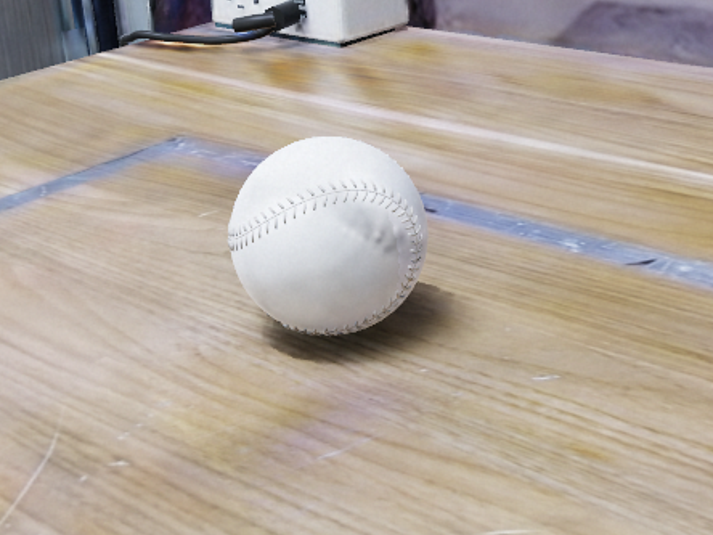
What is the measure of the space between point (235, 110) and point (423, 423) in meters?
0.387

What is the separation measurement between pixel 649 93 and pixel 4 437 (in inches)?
17.53

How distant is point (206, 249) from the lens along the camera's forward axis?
0.576 m

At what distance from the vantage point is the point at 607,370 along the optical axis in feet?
1.477

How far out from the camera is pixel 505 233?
568mm

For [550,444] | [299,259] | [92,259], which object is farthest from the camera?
[92,259]

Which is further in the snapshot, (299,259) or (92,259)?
(92,259)

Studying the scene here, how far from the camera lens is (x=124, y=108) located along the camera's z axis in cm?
79.5

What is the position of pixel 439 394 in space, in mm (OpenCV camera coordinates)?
(28, 43, 443)

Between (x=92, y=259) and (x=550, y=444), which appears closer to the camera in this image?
(x=550, y=444)

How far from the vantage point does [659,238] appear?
0.551 metres

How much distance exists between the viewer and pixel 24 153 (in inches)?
28.56

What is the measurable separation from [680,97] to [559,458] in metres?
0.384

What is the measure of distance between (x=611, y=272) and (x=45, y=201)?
0.289 meters

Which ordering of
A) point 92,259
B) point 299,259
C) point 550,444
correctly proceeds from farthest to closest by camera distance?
1. point 92,259
2. point 299,259
3. point 550,444

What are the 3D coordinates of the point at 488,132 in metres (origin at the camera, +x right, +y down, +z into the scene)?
(0.071, -0.073, 0.699)

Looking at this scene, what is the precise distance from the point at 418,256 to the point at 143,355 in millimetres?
109

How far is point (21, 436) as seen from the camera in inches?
17.26

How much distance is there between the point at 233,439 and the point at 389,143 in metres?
0.299

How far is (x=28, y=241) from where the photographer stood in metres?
0.601

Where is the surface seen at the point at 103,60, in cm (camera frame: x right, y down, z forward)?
(-17.9, -14.6, 91.2)

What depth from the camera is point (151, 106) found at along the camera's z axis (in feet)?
2.604
